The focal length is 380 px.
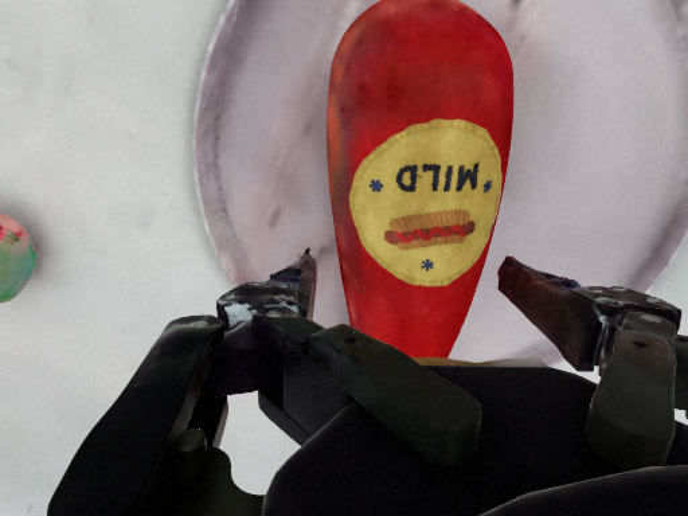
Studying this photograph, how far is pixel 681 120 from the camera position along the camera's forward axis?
204 mm

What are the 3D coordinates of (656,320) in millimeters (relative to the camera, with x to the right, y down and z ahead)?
(81, 16, 100)

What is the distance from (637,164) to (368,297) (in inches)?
6.68

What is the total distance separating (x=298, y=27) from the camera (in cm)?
19.4

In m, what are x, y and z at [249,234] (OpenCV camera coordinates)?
(-0.056, -0.014, 0.227)

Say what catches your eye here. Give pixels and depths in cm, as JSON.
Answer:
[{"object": "red ketchup bottle", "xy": [405, 221], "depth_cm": 14.1}]

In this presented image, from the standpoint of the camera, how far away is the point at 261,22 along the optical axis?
19.3 cm

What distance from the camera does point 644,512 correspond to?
0.082 feet

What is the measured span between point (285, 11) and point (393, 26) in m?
0.089

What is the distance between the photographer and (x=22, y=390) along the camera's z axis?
26.9cm

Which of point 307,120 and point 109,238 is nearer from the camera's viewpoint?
point 307,120

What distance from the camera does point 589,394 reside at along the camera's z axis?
76 millimetres

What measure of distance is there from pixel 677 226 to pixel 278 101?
22.9 cm

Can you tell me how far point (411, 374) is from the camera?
68 mm

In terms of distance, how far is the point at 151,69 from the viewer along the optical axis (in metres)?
0.205

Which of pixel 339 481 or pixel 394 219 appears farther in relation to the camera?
pixel 394 219

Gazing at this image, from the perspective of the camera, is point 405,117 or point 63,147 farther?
point 63,147

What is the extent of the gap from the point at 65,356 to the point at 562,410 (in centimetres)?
29.9
